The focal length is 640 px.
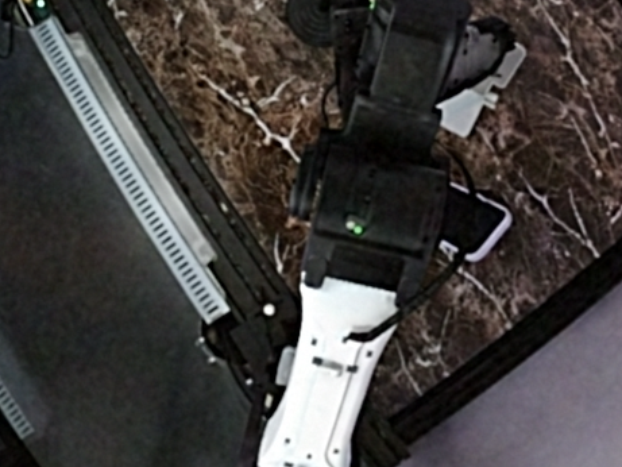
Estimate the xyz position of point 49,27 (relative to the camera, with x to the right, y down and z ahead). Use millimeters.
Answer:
(-421, -314, 912)

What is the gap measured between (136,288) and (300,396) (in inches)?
22.66

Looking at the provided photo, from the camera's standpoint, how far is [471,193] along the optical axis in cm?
35.5

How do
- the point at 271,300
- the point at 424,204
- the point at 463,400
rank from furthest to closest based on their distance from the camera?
the point at 463,400 → the point at 271,300 → the point at 424,204

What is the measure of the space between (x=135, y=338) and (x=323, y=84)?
46.5 centimetres

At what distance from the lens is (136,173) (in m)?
0.909

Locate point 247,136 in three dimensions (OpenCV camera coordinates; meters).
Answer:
(-0.093, -0.139, 0.914)

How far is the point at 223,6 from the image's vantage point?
916mm

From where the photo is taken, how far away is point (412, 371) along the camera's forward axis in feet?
2.984

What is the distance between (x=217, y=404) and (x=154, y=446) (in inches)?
4.79

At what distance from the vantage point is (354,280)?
344 mm

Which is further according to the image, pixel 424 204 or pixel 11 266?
pixel 11 266

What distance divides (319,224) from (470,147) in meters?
0.637

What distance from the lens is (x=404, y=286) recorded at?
0.342 m

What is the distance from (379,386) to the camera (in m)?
0.909

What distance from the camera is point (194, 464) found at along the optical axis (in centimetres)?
90.5

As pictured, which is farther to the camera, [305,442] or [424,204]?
[305,442]

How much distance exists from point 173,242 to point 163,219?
0.036m

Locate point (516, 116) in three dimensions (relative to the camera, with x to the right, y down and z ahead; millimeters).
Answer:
(310, -174, 913)

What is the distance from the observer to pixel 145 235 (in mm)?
909

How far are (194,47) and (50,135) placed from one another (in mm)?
260

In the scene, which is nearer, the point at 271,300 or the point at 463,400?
the point at 271,300

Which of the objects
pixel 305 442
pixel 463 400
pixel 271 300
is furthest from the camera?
pixel 463 400
